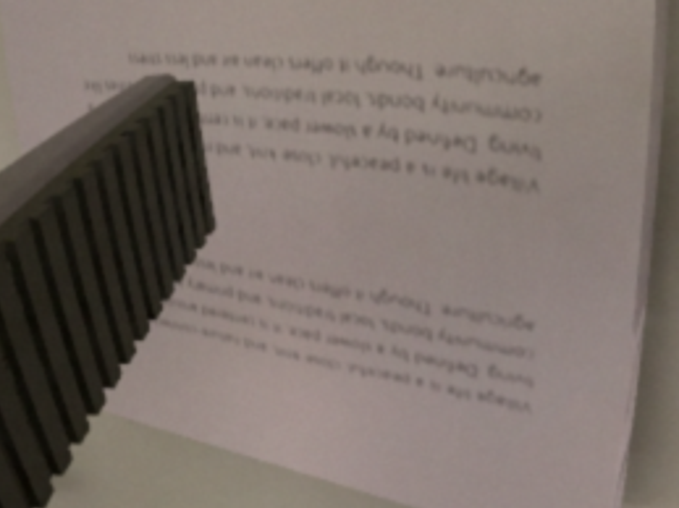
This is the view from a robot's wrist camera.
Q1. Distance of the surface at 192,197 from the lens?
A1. The picture puts the surface at 192,197 at a depth of 9.9 cm.

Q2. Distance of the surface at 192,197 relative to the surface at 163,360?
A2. In the real scene, the surface at 163,360 and the surface at 192,197 are separated by 18.7 cm, point to point.

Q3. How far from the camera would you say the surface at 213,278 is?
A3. From the viewpoint of this photo, the surface at 213,278 is 24.8 cm away.

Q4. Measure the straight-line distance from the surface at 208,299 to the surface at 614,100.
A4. As the crow flies, the surface at 208,299 to the surface at 614,100 is 14.2 cm.

